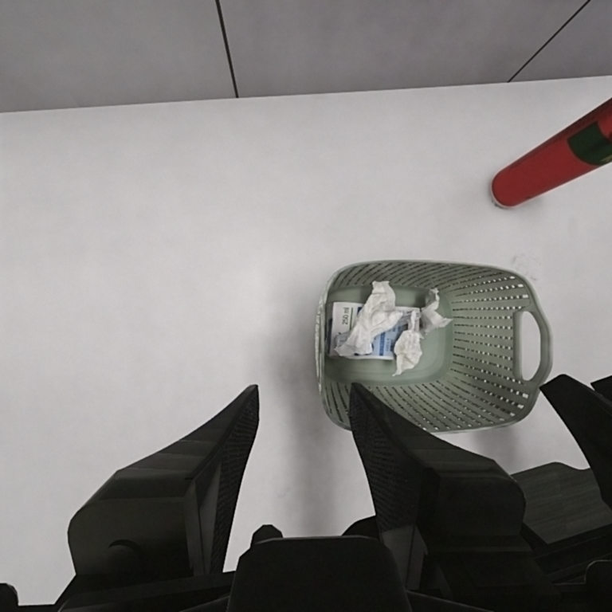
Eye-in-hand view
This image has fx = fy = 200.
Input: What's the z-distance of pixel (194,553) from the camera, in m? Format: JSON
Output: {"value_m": 0.045}
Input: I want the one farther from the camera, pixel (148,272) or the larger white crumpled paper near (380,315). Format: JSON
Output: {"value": "pixel (148,272)"}
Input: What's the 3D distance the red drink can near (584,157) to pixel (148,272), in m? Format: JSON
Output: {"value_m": 0.492}
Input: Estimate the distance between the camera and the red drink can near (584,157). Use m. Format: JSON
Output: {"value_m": 0.203}
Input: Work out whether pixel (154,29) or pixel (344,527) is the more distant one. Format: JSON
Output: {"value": "pixel (344,527)"}
